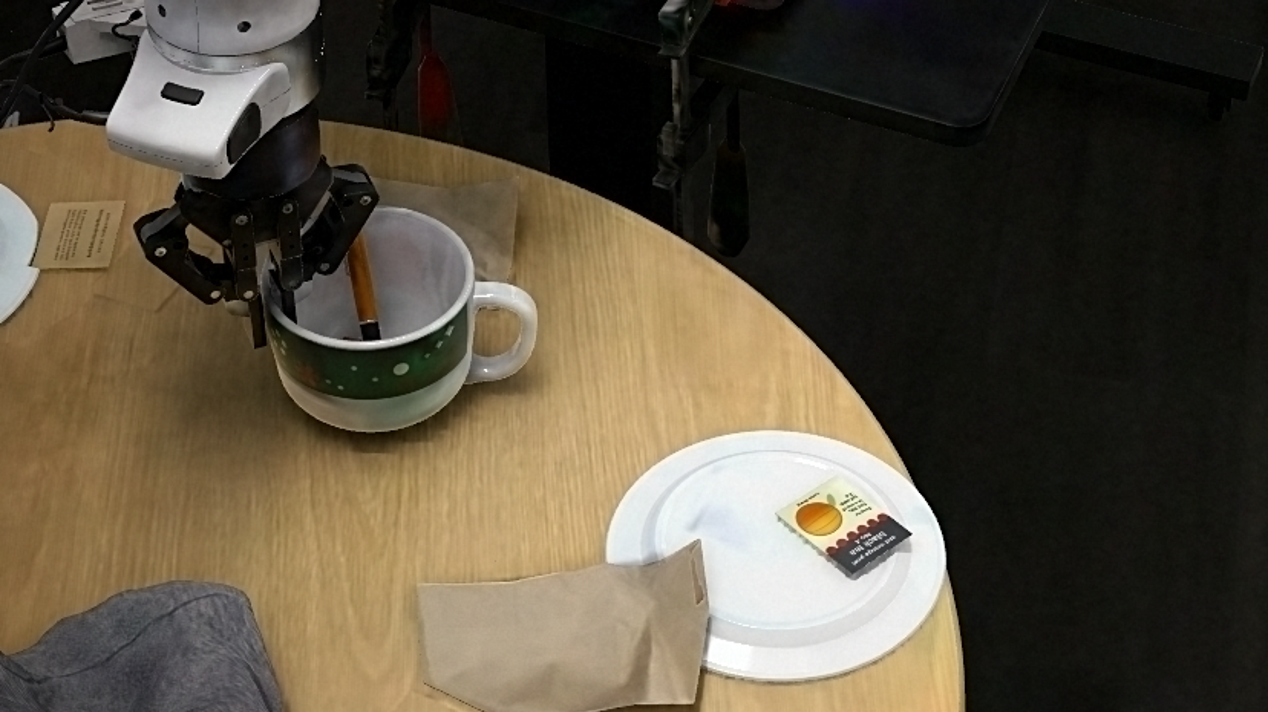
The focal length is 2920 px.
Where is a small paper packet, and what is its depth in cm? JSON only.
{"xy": [88, 245], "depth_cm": 178.2}
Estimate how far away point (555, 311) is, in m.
1.761
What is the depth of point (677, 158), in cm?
186.1
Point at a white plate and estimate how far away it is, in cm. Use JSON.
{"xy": [718, 493], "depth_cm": 164.3}
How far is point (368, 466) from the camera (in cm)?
166.4
